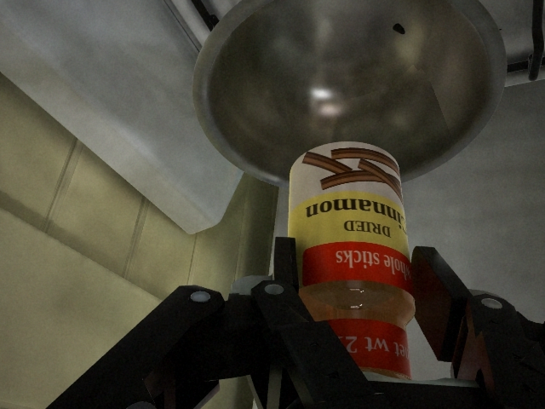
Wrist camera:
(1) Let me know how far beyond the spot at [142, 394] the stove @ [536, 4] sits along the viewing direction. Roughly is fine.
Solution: roughly 0.22 m
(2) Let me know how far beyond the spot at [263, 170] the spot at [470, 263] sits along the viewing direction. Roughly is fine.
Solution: roughly 0.05 m
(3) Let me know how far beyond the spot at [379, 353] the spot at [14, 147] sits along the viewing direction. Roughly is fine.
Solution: roughly 0.17 m
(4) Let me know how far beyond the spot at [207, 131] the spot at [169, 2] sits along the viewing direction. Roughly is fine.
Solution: roughly 0.06 m
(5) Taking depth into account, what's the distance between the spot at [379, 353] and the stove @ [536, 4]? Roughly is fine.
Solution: roughly 0.28 m
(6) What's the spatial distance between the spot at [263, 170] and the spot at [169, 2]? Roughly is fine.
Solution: roughly 0.15 m
